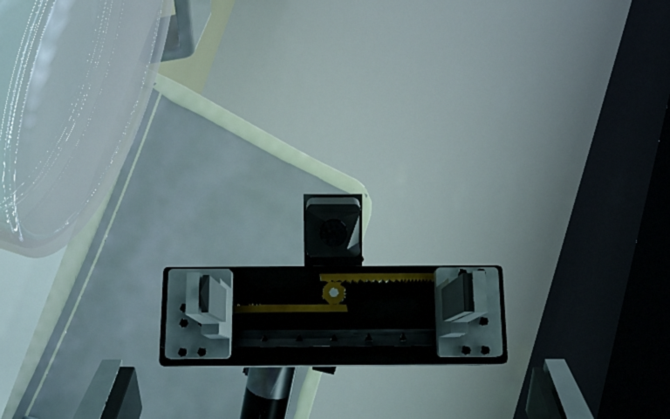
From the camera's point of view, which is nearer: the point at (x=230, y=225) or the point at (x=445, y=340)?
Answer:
point at (x=445, y=340)
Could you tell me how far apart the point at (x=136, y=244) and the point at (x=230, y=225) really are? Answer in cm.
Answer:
11.2
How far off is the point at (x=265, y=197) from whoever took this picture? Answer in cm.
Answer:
87.6
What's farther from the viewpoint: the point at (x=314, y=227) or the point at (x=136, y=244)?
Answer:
point at (x=136, y=244)
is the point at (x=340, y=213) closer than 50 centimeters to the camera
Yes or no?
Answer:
yes
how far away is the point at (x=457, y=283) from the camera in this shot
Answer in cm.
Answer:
24.4
